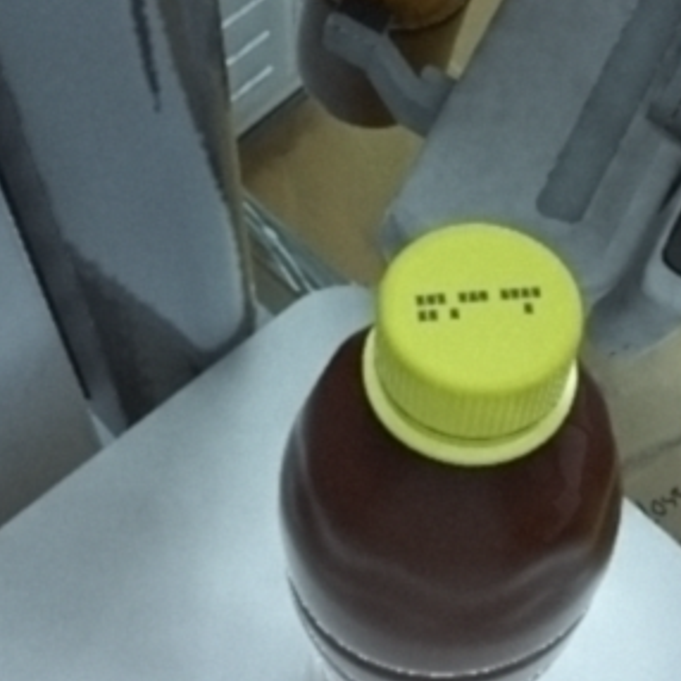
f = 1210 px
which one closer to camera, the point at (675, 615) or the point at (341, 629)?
point at (341, 629)
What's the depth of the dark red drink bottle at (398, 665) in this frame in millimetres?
215
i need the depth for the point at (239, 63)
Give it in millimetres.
1234
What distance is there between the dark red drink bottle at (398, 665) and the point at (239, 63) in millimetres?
1079
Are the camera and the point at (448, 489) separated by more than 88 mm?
Yes.
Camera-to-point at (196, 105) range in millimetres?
324
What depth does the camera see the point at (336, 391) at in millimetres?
199
